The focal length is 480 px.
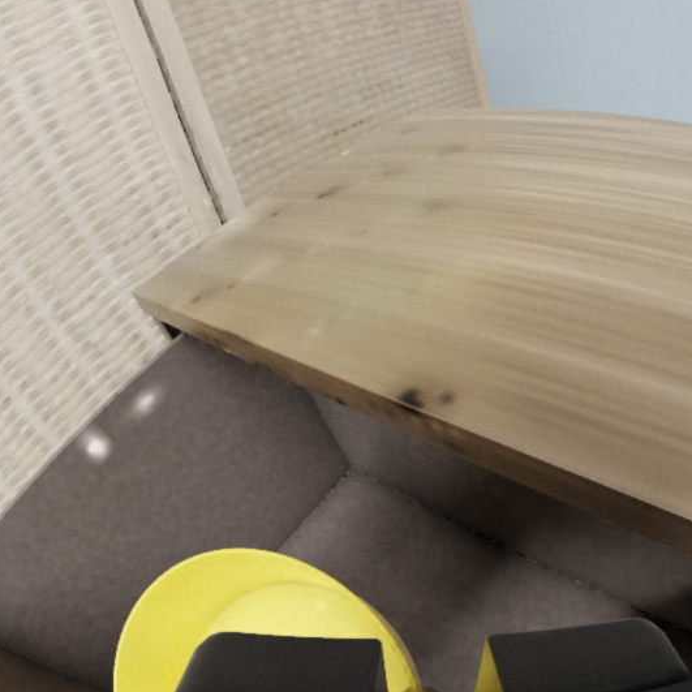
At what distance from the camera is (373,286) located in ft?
0.616

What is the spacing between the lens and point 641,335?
12.4cm

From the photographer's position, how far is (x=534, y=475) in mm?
111

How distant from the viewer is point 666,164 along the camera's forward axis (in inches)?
8.16

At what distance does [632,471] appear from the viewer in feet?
0.307

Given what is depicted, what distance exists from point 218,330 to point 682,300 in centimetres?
17.8

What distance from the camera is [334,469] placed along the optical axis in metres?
0.388

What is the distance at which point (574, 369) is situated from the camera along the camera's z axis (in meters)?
0.123

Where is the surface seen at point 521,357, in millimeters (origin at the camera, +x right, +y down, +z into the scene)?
(50, 3, 133)

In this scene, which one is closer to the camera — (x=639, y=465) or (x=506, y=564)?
(x=639, y=465)

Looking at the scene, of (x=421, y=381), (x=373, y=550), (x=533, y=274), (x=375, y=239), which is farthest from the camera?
(x=373, y=550)

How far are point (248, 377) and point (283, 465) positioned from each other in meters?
0.080

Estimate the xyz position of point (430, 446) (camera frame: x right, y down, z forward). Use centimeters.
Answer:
(4.9, 5.8, 27.4)

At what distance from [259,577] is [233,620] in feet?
0.096

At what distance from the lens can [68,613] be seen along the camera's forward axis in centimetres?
23.5

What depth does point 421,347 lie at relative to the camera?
150 millimetres

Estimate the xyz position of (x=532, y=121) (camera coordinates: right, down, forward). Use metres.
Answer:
(0.128, -0.166, 0.308)

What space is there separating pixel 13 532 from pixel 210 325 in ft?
0.528

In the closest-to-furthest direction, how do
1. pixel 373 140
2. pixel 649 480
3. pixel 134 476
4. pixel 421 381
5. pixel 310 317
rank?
pixel 649 480
pixel 421 381
pixel 310 317
pixel 134 476
pixel 373 140

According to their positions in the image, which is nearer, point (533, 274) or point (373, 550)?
point (533, 274)

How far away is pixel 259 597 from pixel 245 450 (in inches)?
5.86

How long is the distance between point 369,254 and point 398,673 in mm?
170

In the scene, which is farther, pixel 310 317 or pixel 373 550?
pixel 373 550
